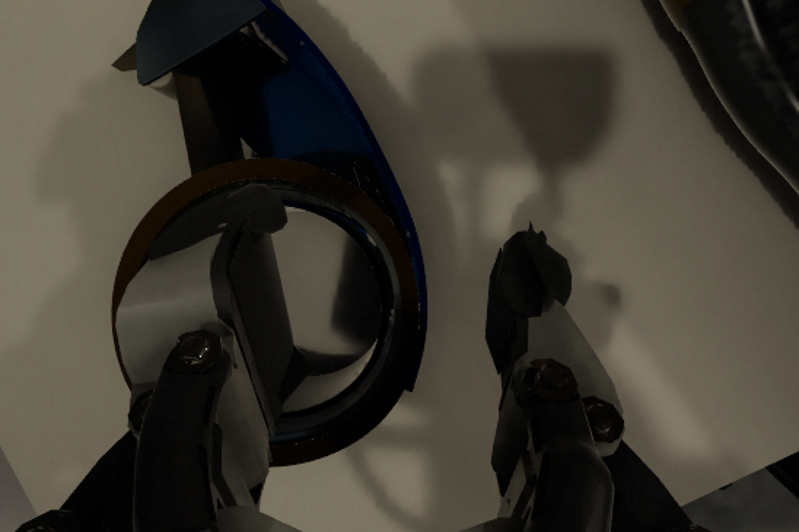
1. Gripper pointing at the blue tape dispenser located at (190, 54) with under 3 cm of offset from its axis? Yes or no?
No
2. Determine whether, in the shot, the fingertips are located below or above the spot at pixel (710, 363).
Above
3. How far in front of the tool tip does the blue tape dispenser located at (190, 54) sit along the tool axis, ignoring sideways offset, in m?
0.041 m
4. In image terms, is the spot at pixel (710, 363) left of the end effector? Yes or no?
No
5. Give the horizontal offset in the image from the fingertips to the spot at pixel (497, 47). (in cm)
4.0 cm right
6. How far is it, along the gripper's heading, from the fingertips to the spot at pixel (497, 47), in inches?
3.9 in
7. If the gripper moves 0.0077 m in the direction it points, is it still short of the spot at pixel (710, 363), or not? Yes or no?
Yes
